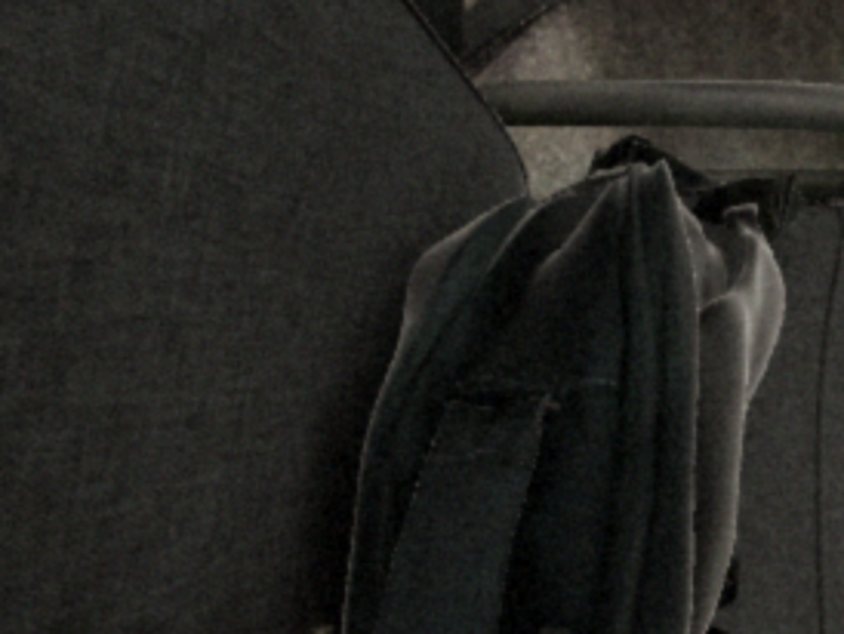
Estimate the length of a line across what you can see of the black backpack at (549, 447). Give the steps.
True size ≈ 12.9 cm
Opposite edges: (366, 439), (738, 457)
Size in pixels = √((738 − 366)² + (457 − 439)²) = 372 px
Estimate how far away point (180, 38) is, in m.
0.141
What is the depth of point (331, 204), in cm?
20.4
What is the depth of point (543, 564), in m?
0.161
